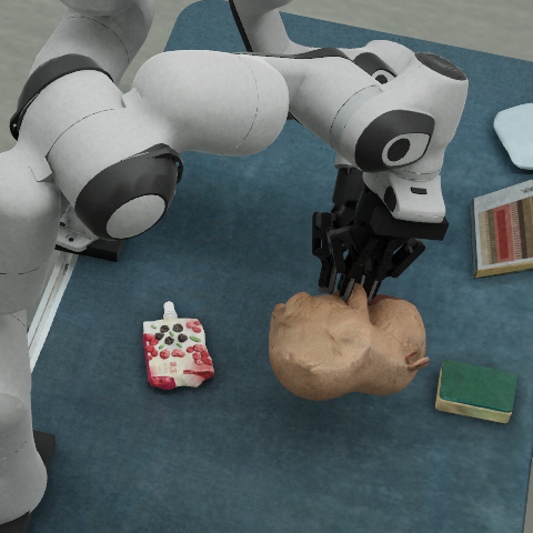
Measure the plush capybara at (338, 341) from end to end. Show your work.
Real size ≈ 20.7 cm
Opposite edges: (268, 347), (425, 334)
Size in pixels = √((425 − 268)² + (347 − 334)²) = 158 px
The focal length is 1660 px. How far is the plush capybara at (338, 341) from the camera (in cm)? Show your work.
Distance from the camera = focal length × real size / size in pixels = 1660 × 20.7 / 158 = 217.5 cm
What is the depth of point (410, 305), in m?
2.177
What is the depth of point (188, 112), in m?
1.708
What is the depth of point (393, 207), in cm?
200.2
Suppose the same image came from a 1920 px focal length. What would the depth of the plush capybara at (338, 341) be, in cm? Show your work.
Distance from the camera = focal length × real size / size in pixels = 1920 × 20.7 / 158 = 251.5 cm
